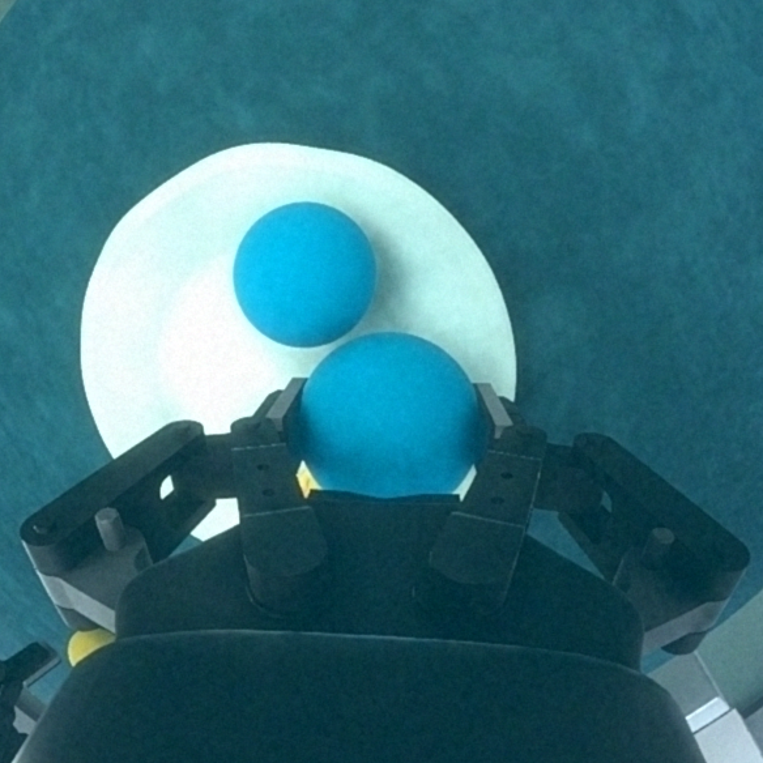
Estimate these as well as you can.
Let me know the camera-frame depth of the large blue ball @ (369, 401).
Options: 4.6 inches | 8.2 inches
4.6 inches
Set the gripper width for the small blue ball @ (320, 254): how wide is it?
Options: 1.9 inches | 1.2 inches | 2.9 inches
1.9 inches
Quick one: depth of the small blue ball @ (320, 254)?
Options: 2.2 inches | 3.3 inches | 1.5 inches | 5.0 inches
5.0 inches
